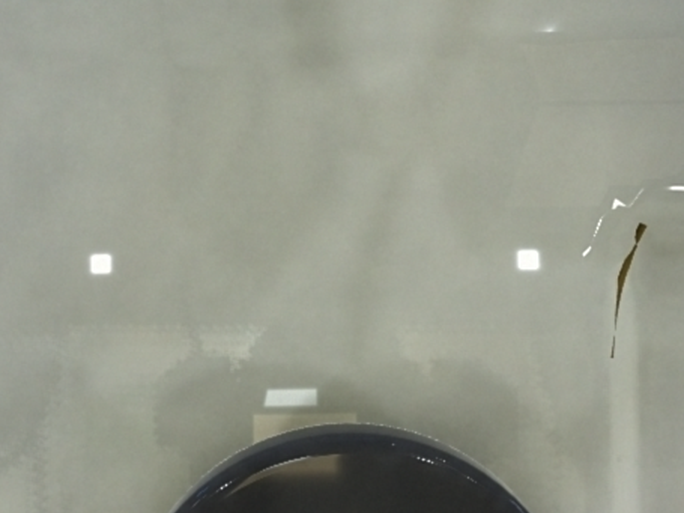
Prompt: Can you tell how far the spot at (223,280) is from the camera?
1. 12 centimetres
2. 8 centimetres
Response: 1. 12 centimetres

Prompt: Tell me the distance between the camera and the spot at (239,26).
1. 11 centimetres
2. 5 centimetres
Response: 1. 11 centimetres

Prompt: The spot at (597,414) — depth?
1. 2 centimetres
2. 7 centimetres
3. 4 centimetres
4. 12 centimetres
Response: 4. 12 centimetres

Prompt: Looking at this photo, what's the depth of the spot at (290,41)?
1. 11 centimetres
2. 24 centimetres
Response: 1. 11 centimetres

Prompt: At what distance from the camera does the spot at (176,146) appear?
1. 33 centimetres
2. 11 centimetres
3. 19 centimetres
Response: 2. 11 centimetres

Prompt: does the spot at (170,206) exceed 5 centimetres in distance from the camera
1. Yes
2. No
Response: 1. Yes

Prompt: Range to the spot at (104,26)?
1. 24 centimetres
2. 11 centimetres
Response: 2. 11 centimetres

